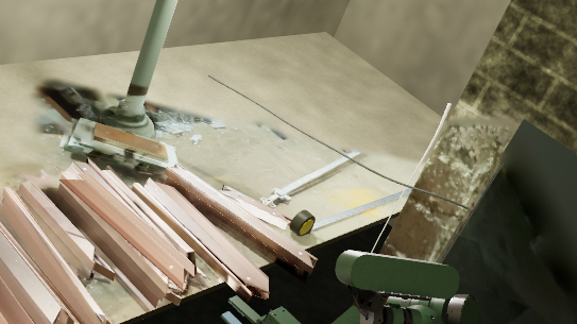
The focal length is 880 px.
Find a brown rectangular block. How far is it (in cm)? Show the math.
Location: (157, 150)
Endpoints: (94, 130), (167, 153)
Size in the image = √((167 − 94)² + (153 − 130)²) = 77 px
Physical size ≈ 18.5 cm
Depth = focal length × physical size / size in the image = 880 × 18.5 / 77 = 211.4 cm
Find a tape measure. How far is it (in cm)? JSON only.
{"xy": [302, 226], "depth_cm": 212.6}
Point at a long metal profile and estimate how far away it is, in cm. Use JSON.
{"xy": [73, 289], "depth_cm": 165.4}
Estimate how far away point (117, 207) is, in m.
1.83
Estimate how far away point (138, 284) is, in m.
1.78
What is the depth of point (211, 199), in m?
2.06
